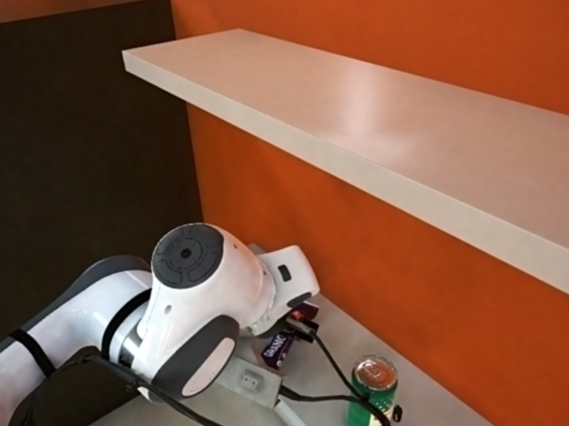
Can you tell how far the spot at pixel (543, 208) is from the camera (cm)?
Approximately 30.4 cm
What distance is the spot at pixel (224, 95) from the camera at (cm)?
Approximately 49.4 cm
For the log: distance between the spot at pixel (224, 95) and the spot at pixel (73, 17) (cm)?
Approximately 48.1 cm
For this photo, is the spot at pixel (152, 386) or the spot at pixel (73, 17) closer to the camera?
The spot at pixel (152, 386)
